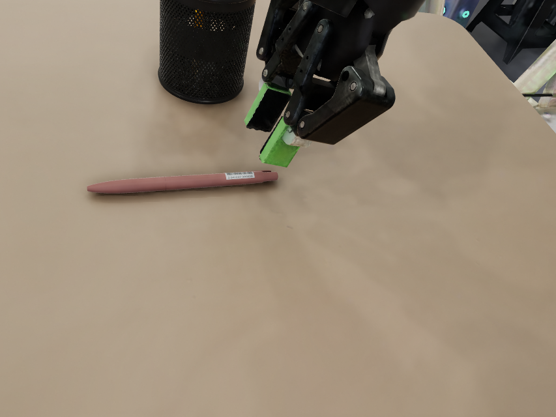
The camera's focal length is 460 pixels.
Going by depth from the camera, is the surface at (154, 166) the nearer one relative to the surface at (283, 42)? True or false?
false
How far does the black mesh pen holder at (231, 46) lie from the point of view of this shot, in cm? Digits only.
38.7
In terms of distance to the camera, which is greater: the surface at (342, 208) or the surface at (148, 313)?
surface at (342, 208)
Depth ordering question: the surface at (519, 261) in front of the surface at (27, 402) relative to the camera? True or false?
false
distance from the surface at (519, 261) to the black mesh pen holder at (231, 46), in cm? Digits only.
29.7
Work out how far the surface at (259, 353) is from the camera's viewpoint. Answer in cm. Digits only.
27.5
